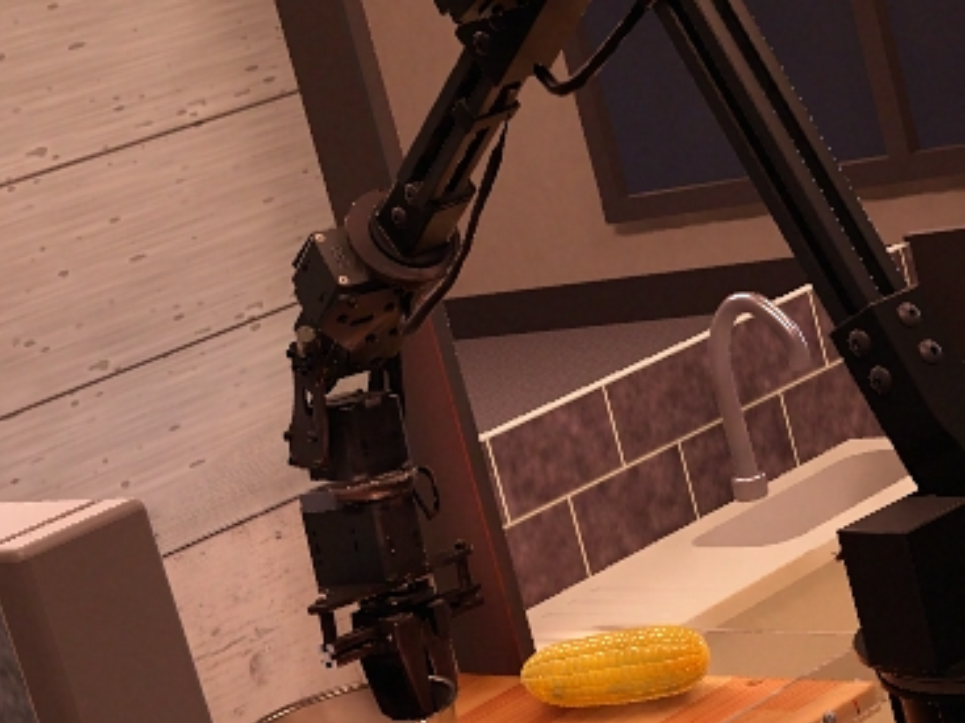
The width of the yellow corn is 3.2 centimetres.
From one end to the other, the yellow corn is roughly 8.8 centimetres.
